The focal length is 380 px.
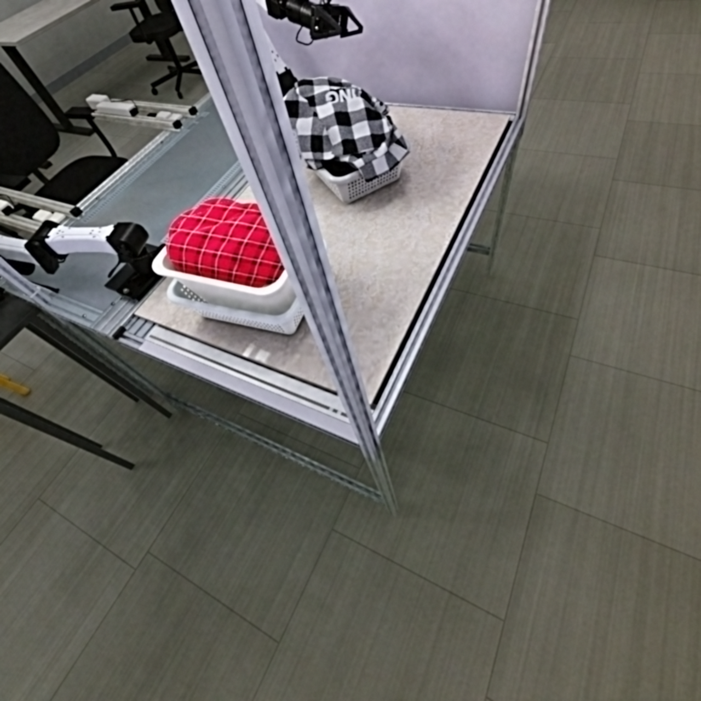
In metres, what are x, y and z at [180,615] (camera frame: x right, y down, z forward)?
(-0.577, 0.900, 1.302)

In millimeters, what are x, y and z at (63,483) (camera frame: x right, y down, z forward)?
(-1226, 567, 1639)

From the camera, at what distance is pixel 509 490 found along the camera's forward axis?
1348 mm

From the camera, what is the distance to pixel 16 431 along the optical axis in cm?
182.4

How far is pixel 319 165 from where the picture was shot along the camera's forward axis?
1.057 m

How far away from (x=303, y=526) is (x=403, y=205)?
113.9 cm

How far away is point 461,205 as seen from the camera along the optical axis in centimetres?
105.3

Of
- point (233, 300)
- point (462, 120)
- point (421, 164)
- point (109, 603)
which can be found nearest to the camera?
point (233, 300)

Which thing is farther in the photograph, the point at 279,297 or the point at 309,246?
the point at 279,297

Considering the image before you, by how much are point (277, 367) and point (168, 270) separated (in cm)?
31.5

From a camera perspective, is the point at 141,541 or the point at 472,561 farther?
the point at 141,541

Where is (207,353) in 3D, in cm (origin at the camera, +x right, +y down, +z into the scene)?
(-34.8, 0.7, 93.2)

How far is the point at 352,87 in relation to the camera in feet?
3.287

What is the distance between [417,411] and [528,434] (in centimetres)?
41.9

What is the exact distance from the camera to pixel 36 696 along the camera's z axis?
4.080ft

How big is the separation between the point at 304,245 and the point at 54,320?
4.701 feet

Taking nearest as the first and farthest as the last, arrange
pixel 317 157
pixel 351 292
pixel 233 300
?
pixel 233 300
pixel 351 292
pixel 317 157

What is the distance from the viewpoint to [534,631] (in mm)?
1135

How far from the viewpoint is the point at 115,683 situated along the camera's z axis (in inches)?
48.39

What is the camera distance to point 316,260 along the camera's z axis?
351 mm

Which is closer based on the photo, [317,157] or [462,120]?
[317,157]

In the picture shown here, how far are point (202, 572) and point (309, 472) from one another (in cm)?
49.9

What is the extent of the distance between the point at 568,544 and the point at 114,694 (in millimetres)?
1521
